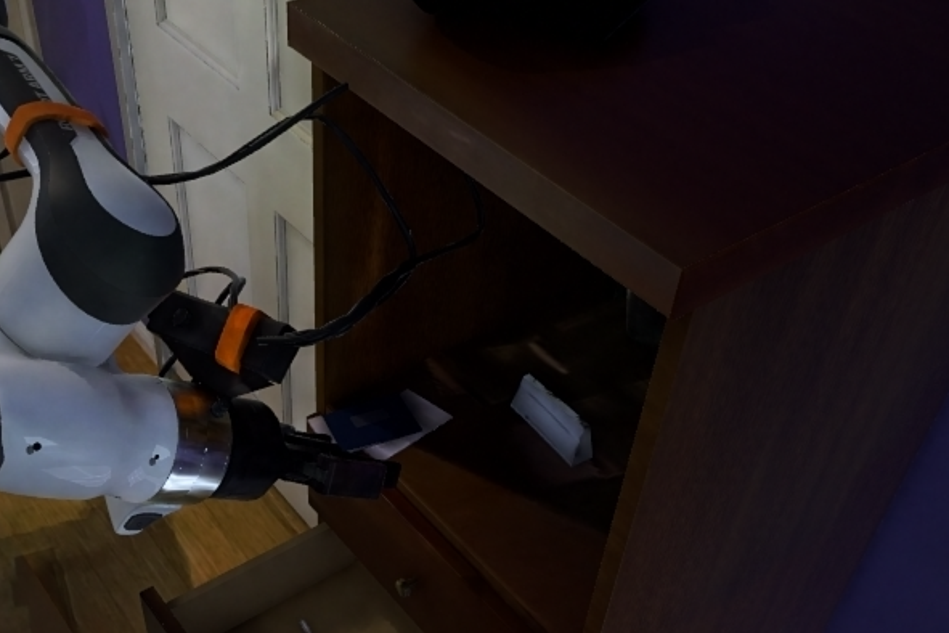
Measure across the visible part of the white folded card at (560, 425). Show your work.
Real span ≈ 9.4 cm
Opposite edges: (520, 385), (592, 457)
Span in the image = √((592 - 520)² + (457 - 385)²) = 102 px
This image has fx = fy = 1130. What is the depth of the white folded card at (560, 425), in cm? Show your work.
Distance from the camera = focal length · real span / span in the image = 1130 · 9.4 / 102 = 104.1 cm
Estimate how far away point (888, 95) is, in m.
0.70
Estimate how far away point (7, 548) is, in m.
2.33
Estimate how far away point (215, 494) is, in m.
0.79
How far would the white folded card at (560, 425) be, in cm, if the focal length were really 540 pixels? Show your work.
Distance from the camera = focal length · real span / span in the image = 540 · 9.4 / 102 = 49.8 cm
